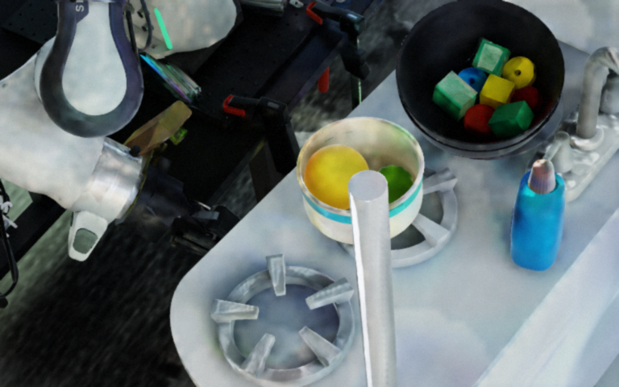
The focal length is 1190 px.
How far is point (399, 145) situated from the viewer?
1.199 m

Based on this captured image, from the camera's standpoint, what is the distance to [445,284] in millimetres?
1163

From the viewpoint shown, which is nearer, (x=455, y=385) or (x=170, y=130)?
(x=455, y=385)

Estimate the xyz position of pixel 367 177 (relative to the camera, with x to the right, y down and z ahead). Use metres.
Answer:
(0.039, -0.010, 0.793)

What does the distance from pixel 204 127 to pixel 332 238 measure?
649 millimetres

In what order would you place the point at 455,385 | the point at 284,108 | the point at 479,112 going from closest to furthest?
1. the point at 455,385
2. the point at 479,112
3. the point at 284,108

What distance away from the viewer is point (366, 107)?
131.9 cm

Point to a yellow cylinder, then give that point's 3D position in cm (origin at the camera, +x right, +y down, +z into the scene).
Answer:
[520, 66], at (22.2, -13.4, 125.7)

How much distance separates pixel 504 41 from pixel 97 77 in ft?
1.429

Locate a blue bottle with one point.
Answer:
(546, 231)

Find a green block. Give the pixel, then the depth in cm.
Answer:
(491, 64), 125.3 cm

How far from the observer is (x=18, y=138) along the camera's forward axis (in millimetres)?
1207

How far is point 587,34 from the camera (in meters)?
1.319

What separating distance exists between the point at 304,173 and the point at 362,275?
33.5cm

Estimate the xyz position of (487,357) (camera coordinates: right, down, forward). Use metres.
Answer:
(0.165, 0.152, 1.107)

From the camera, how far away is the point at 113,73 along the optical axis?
114.1 cm

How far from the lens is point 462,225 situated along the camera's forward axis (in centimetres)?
120.5

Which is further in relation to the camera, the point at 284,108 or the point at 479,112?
the point at 284,108

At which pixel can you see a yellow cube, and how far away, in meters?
(492, 93), 1.243 meters

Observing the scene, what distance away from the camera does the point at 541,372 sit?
1266 mm

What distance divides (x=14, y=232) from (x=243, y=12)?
101.2 cm
